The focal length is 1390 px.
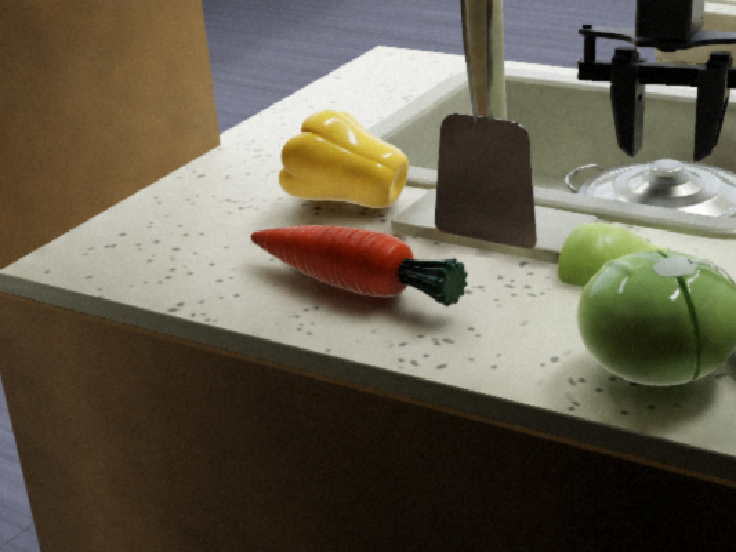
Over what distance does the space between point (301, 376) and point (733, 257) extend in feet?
0.71

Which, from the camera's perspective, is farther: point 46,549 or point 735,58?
point 735,58

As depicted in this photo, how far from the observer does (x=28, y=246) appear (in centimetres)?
72.4

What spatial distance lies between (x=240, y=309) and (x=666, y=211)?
221mm

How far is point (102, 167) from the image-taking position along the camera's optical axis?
29.96 inches

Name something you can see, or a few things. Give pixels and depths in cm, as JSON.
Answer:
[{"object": "carrot", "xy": [358, 271], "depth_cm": 63.7}, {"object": "silver pot", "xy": [583, 191], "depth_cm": 78.9}, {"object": "spatula", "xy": [472, 162], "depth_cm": 54.7}, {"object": "yellow bell pepper", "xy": [334, 160], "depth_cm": 72.3}]

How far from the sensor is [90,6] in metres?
0.73

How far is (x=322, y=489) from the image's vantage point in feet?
2.10

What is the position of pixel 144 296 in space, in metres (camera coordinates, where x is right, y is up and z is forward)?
(-0.108, -0.010, 0.672)

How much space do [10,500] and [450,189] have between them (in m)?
1.07

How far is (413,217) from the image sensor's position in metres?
0.71

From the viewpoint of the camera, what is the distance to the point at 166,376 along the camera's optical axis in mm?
667

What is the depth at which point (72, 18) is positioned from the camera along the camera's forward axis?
721 mm

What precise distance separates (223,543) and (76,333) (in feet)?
0.42

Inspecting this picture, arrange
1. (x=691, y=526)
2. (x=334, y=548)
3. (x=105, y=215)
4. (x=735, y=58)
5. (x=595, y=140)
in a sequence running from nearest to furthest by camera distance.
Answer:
(x=691, y=526) < (x=334, y=548) < (x=105, y=215) < (x=595, y=140) < (x=735, y=58)

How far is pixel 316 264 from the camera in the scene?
2.143 feet

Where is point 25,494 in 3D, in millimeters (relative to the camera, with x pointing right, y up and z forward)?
(-372, -238, 1515)

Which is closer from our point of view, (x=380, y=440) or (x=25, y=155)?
(x=380, y=440)
